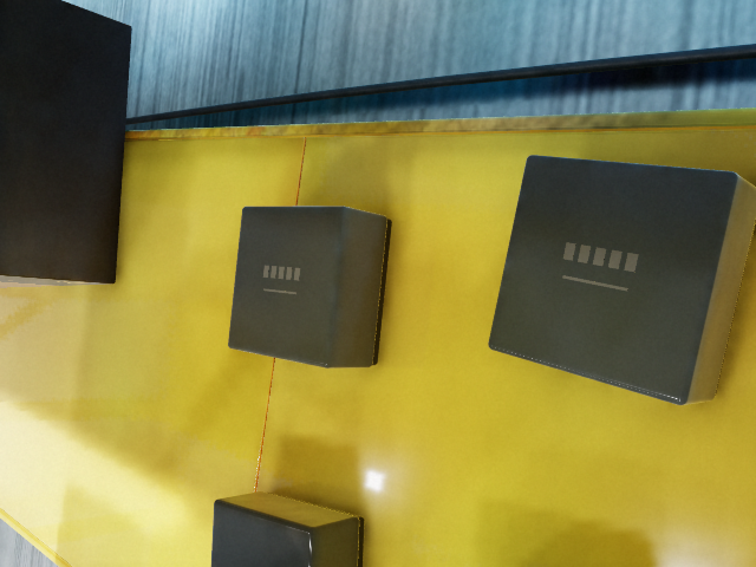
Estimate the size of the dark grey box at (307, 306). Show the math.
Actual size ≈ 11.2 cm
Endpoints: (301, 363), (318, 205)
Size in pixels = √((318 - 301)² + (363 - 205)²) = 159 px
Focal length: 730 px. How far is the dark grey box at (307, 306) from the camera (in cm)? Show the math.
Depth = focal length · actual size / size in pixels = 730 · 11.2 / 159 = 51.4 cm
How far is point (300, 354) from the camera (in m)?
0.51
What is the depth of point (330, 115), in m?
0.91
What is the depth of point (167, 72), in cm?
116.9
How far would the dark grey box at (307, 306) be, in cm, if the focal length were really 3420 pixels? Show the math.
Depth = focal length · actual size / size in pixels = 3420 · 11.2 / 159 = 240.9 cm
